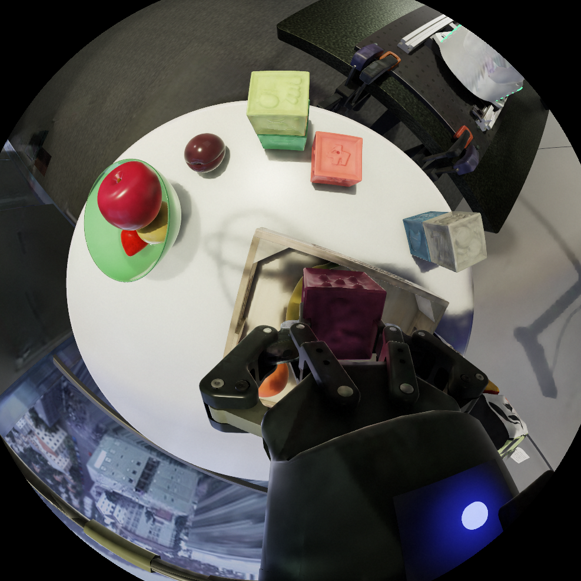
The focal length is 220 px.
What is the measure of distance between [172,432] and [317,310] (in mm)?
564

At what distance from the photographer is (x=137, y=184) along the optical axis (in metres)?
0.158

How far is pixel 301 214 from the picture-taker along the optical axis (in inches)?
10.90

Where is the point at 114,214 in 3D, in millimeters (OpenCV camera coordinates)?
(-172, -76, 159)

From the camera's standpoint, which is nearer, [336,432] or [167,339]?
[336,432]

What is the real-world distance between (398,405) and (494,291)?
1061 millimetres

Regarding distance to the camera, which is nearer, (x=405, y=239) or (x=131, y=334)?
(x=405, y=239)

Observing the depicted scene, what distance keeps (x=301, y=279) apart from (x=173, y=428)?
19.64 inches

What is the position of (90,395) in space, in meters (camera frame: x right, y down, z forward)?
(-0.916, 0.478, 0.630)

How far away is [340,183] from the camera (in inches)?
10.16

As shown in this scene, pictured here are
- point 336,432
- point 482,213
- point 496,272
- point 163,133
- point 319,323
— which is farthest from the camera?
point 496,272

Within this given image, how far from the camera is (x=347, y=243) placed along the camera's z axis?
0.288 meters

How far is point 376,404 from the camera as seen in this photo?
7.2cm

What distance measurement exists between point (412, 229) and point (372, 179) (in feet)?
0.285

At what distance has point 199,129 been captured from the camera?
0.769ft

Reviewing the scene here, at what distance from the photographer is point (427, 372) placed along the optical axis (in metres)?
0.114

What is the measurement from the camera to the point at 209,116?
229 millimetres

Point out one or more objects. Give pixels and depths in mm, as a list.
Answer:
- dark red plum [200, 146]: 201 mm
- yellow-green block [272, 105]: 145 mm
- red block [346, 165]: 212 mm
- dark pink block [334, 296]: 137 mm
- green block [290, 140]: 221 mm
- red apple [135, 187]: 157 mm
